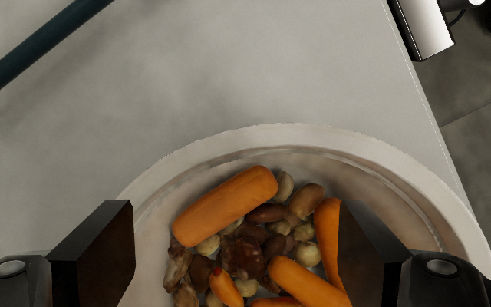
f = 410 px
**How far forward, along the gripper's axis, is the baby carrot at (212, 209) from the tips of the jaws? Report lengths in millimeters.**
57mm

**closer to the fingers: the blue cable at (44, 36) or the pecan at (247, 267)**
the pecan

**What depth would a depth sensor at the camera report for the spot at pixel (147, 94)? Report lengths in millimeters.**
185mm

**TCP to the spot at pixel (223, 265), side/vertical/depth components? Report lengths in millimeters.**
left 7mm, down 45mm, forward 65mm

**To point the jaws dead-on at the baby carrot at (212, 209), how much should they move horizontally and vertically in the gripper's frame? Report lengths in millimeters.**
left 11mm, down 15mm

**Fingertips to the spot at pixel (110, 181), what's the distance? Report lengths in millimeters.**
98mm

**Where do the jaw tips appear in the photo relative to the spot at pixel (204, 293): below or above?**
above

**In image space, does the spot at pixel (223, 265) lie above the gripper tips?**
no

